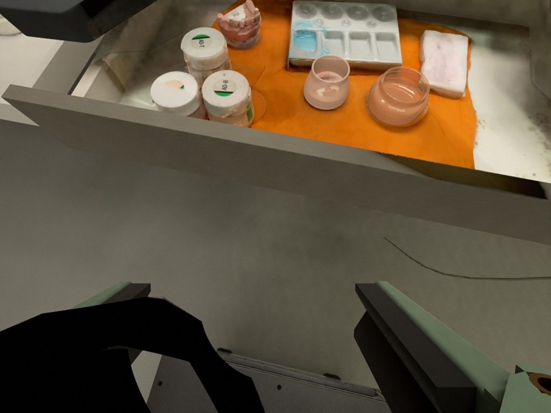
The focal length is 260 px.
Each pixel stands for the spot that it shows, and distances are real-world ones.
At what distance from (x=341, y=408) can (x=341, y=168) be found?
21.05 inches

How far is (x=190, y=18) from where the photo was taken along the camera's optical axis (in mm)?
440

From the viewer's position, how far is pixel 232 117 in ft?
1.061

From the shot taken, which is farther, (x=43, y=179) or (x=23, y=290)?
(x=43, y=179)

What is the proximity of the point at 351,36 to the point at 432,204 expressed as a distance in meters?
0.286

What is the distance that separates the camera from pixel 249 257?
101.7cm

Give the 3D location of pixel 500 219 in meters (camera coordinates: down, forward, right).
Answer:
(0.014, 0.290, 0.251)

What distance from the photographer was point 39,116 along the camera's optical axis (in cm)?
30.3

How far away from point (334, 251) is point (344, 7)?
798mm

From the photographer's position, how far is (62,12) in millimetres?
265

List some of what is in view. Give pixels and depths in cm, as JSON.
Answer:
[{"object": "white sponge", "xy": [448, 47], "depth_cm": 39.5}, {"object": "round glass jar", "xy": [390, 101], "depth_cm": 32.9}, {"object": "pink dental model", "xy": [241, 36], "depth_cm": 38.8}]

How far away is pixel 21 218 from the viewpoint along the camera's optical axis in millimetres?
1076

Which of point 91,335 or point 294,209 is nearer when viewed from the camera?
point 91,335

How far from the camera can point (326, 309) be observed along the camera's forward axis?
95.1 centimetres

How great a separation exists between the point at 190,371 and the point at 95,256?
716 mm

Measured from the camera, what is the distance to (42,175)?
1.146m

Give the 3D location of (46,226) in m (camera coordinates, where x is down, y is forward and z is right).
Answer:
(0.081, 1.064, -0.940)
